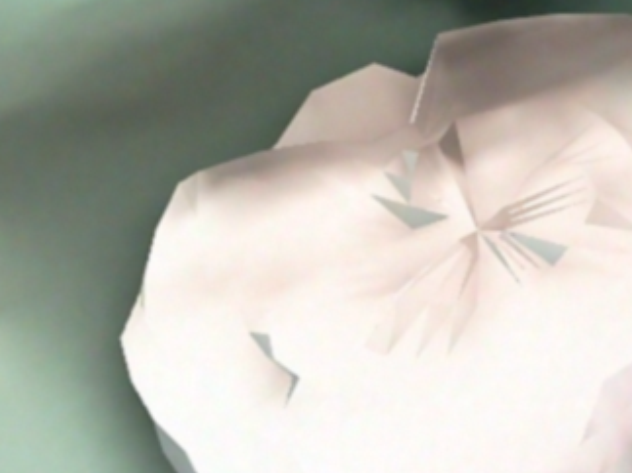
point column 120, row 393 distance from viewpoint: 0.382 m
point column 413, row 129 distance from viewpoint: 0.385 m
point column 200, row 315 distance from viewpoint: 0.371 m
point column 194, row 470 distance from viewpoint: 0.360 m
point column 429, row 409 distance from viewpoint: 0.346 m
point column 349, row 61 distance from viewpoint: 0.421 m
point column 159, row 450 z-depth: 0.373 m
